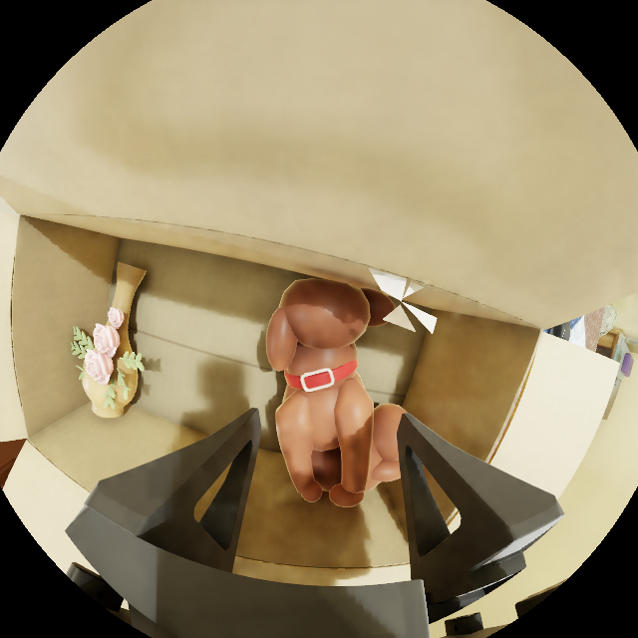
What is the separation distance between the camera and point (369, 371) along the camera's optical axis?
0.17 metres

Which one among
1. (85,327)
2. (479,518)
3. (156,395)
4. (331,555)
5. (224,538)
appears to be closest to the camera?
(479,518)

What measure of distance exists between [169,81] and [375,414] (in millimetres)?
170

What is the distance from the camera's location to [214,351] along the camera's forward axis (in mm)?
167

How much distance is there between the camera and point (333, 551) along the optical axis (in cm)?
9.4

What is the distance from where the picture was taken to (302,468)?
122 mm

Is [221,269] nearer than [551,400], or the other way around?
[551,400]

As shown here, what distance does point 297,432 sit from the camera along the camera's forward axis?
11.9cm

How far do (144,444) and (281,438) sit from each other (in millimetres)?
110

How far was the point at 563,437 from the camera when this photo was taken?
6.8 centimetres

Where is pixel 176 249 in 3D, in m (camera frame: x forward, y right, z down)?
(0.157, -0.104, -0.051)

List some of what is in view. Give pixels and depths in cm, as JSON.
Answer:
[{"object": "pink flower vase", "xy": [112, 389], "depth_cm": 12.5}, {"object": "brown dog figurine", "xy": [306, 340], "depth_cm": 11.5}]

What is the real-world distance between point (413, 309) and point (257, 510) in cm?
14.1

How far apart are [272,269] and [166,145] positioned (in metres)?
0.13

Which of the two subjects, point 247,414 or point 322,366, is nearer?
point 247,414

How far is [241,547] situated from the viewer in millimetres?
84

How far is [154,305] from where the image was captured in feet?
0.53

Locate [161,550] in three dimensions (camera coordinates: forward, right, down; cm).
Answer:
(2.3, -2.7, 4.0)
